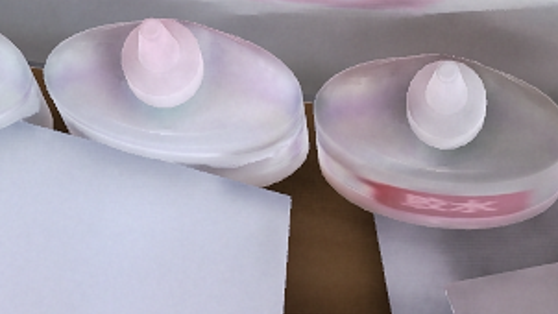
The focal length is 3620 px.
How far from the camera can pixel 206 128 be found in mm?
692

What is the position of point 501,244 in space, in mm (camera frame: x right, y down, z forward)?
(46, 18, 745)

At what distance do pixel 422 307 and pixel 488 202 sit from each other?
0.036m

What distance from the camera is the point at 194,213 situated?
71.5 centimetres

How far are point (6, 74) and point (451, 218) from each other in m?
0.099

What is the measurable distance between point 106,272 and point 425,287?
0.072 m

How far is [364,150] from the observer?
27.39 inches

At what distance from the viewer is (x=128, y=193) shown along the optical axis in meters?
0.716

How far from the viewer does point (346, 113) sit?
695 mm

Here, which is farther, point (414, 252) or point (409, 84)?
point (414, 252)

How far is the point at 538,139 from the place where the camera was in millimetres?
693

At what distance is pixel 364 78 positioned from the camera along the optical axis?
2.280 feet

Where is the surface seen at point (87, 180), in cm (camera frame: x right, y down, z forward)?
(-3.8, 0.5, 71.6)

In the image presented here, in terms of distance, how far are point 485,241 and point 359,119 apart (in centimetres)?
6.3

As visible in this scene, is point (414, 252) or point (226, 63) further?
point (414, 252)

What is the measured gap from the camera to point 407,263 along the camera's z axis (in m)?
0.745
